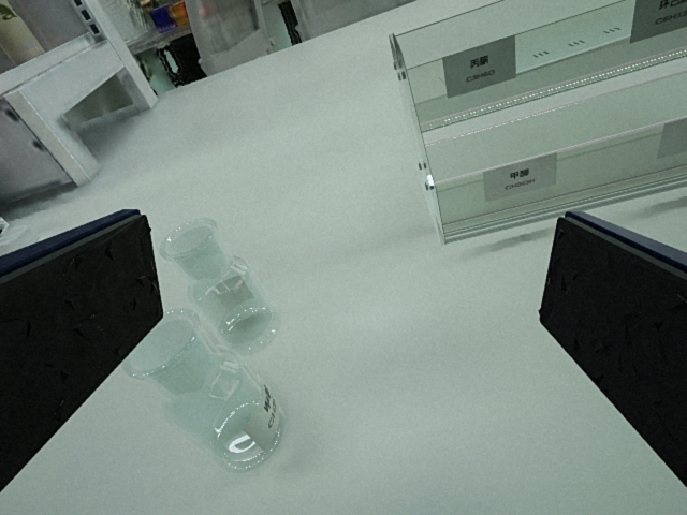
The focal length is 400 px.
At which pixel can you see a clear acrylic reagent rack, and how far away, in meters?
[506,159], 0.314 meters

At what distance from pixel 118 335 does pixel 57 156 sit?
27.49 inches

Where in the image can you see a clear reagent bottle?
[173,363]

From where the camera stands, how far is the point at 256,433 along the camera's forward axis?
0.198 meters

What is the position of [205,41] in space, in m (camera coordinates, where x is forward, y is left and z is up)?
(1.236, 0.424, 0.664)

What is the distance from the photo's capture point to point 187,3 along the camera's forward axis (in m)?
1.154

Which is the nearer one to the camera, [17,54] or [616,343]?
[616,343]

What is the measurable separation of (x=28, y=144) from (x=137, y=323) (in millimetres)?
713

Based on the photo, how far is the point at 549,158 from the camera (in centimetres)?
25.4

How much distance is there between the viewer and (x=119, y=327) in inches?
3.04

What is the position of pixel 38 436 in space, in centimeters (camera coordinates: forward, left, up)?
(5.7, 4.3, -2.5)

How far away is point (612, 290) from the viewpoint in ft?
0.219

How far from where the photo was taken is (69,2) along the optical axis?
0.793 metres

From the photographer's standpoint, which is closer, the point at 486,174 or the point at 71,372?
the point at 71,372

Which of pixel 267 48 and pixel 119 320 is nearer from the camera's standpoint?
pixel 119 320

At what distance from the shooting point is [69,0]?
0.780 metres

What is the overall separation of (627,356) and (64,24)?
108.3cm

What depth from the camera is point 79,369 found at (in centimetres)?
6.6

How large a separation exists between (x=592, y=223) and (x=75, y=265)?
92 millimetres
